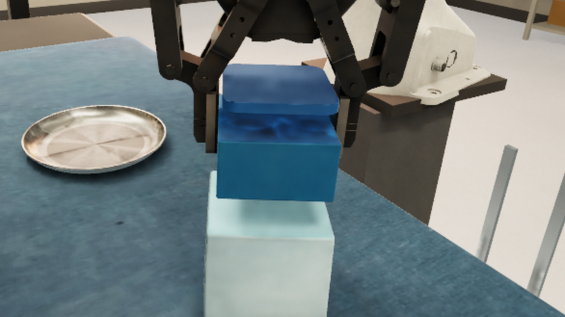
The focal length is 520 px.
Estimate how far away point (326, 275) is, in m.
0.289
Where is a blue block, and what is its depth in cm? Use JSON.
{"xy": [284, 162], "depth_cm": 26.5}
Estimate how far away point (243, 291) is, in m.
0.294
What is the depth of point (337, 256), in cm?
36.5
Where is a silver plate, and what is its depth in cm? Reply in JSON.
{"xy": [70, 147], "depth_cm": 50.3}
